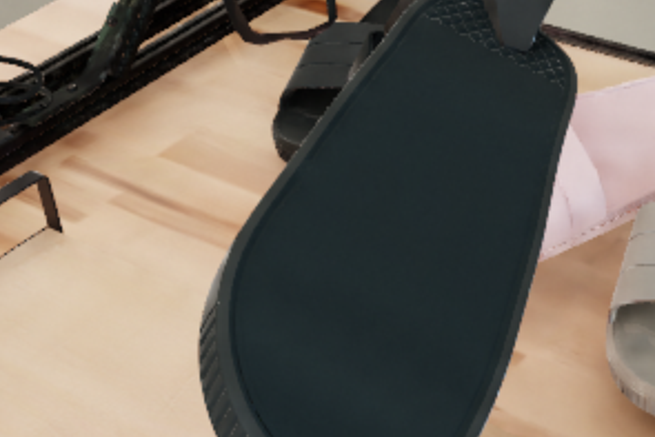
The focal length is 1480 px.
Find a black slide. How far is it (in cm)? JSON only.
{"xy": [414, 285], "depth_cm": 46.0}
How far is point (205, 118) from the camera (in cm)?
109.1
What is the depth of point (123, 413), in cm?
60.8
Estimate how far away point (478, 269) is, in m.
0.475
